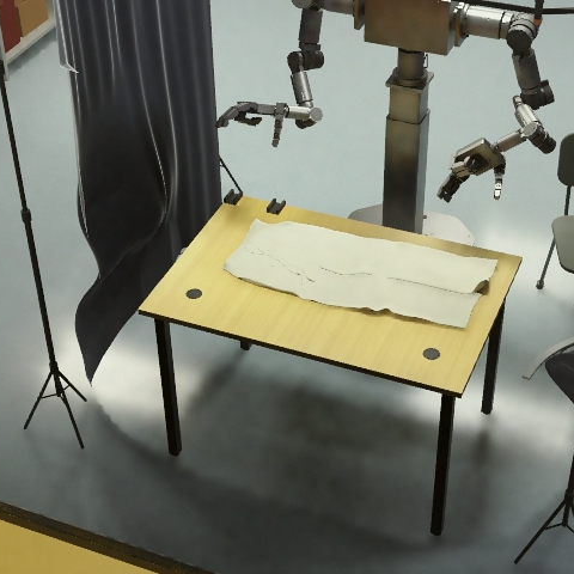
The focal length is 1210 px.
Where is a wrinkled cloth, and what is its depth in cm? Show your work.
Pixel: (414, 289)
Endpoints: (236, 249), (481, 295)
Apparent span = √((481 - 236)² + (295 - 249)²) = 249 px
Physical span ≈ 92.0 cm
Depth = focal length × physical span / apparent span = 1210 × 92.0 / 249 = 447.1 cm
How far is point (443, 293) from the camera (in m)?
4.311
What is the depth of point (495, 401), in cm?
496.9
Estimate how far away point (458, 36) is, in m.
4.366
